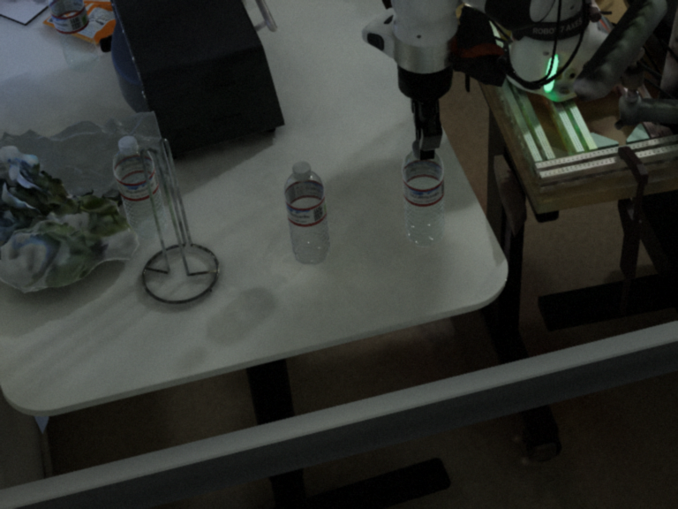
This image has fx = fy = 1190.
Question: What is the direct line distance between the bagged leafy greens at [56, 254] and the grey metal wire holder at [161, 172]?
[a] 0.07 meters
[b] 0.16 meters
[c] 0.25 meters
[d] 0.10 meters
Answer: c

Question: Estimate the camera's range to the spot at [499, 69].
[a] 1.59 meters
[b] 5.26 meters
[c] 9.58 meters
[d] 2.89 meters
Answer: a

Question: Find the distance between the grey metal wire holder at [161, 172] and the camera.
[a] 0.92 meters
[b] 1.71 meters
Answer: b

